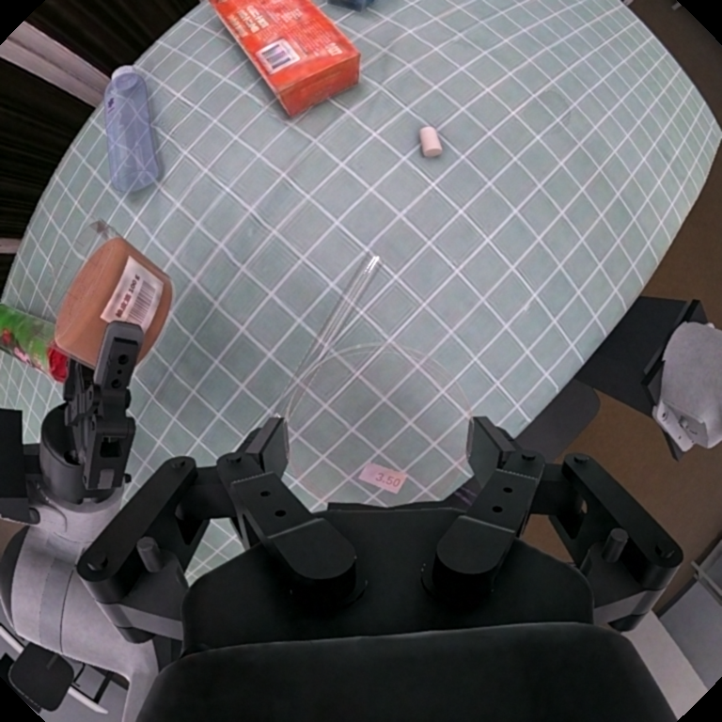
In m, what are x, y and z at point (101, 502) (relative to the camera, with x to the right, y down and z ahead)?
(-0.207, 0.113, 0.189)

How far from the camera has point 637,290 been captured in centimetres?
30.7

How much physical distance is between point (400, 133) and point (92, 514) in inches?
17.29

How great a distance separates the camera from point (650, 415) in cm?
39.3

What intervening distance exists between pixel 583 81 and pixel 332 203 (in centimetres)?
38.2

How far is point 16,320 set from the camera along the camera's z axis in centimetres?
26.6

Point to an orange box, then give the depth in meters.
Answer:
(291,66), 0.209 meters

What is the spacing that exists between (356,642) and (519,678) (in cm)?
1.4

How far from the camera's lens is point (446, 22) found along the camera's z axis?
23.7 cm

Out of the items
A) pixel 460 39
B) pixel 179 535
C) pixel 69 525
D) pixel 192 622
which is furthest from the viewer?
pixel 460 39

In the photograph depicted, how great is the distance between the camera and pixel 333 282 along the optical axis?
311 millimetres

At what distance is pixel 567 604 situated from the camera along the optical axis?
4.0cm

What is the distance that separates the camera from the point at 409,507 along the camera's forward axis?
0.079m

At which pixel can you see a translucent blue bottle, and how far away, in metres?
(122, 94), 0.210 metres

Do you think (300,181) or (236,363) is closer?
(300,181)

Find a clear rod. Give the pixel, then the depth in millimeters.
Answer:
(308, 361), 308 millimeters

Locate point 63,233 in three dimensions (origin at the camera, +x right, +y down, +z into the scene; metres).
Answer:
(-0.400, -0.171, 0.292)

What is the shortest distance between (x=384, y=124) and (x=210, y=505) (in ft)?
1.139

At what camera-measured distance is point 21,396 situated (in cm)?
34.4

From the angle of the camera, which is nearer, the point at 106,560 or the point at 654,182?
the point at 106,560

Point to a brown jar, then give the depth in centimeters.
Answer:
(130,282), 14.2 centimeters
